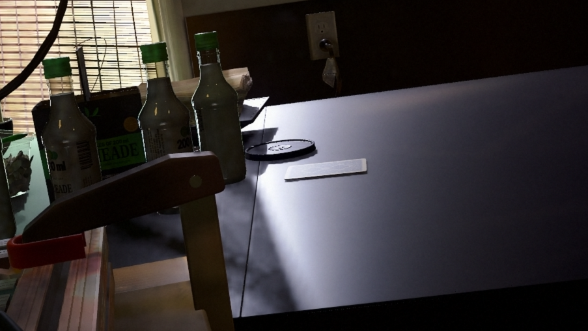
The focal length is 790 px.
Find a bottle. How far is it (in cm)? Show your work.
Pixel: (214, 134)
Edges: (207, 49), (227, 184)
Apparent span = sqrt((227 - 207)^2 + (184 - 49)^2) = 136 px
Real span ≈ 14.7 cm
Distance = focal length * real span / apparent span = 790 * 14.7 / 136 = 85.4 cm
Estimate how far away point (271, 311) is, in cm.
50.1
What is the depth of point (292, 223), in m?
0.688
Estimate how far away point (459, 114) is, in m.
1.100
